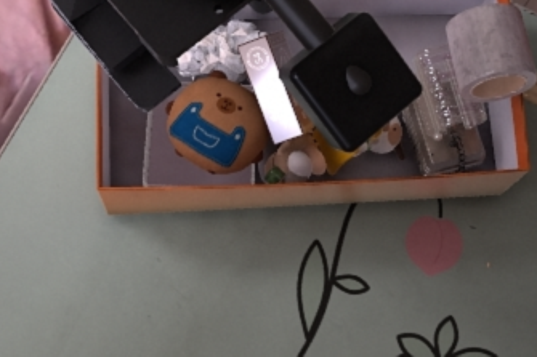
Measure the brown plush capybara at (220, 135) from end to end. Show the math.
Real span ≈ 5.9 cm
Endpoints: (196, 80), (237, 172)
Span in pixels = √((237 - 196)² + (172 - 80)²) = 101 px
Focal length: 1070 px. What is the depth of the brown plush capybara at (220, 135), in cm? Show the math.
Depth = focal length × real span / span in pixels = 1070 × 5.9 / 101 = 62.5 cm
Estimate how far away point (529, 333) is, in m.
0.66
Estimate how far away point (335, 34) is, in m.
0.42
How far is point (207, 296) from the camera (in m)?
0.63
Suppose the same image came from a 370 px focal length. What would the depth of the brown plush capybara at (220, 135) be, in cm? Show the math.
Depth = focal length × real span / span in pixels = 370 × 5.9 / 101 = 21.6 cm
